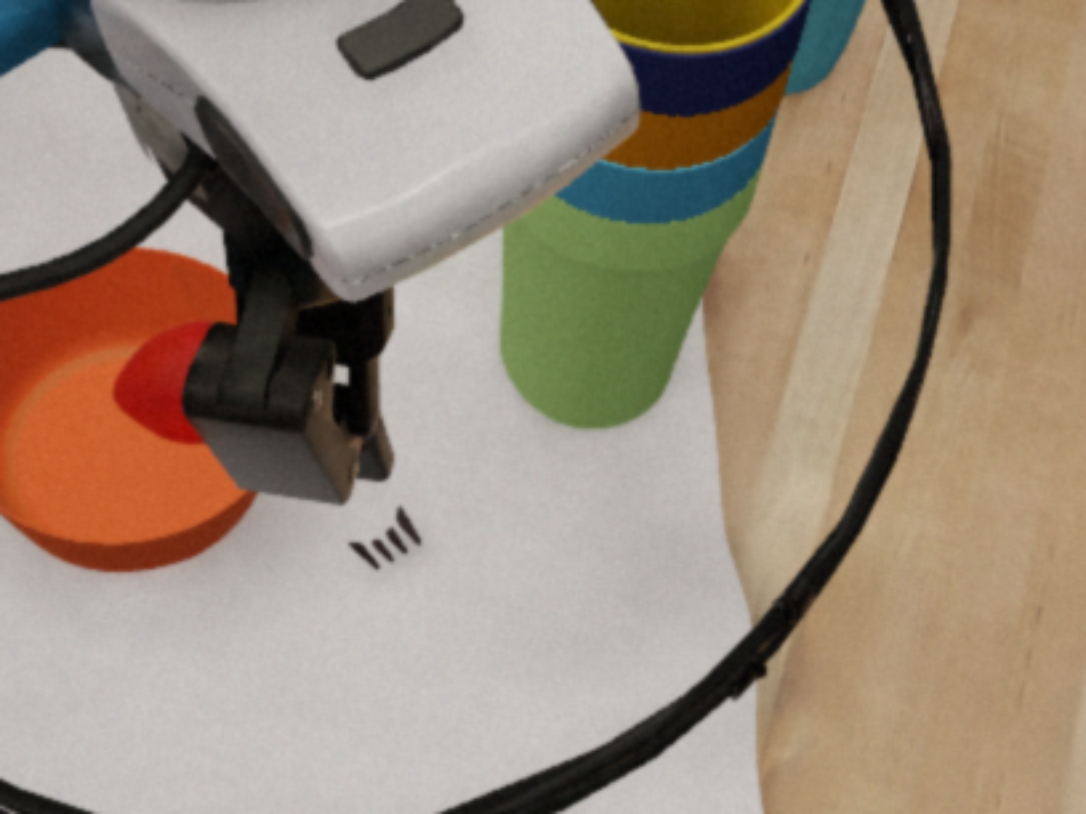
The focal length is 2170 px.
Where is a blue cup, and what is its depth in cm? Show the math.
Location: (658, 206)
Edges: (577, 207), (766, 156)
Apparent span = √((766 - 577)² + (207 - 156)²) = 196 px
True span ≈ 6.3 cm
Distance = focal length · true span / apparent span = 2170 · 6.3 / 196 = 69.8 cm
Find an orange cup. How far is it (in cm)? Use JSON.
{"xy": [658, 147], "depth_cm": 64.7}
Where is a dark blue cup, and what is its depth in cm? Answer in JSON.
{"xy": [696, 91], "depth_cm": 62.6}
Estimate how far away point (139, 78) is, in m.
0.38
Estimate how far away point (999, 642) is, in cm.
78.6
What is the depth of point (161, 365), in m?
0.76
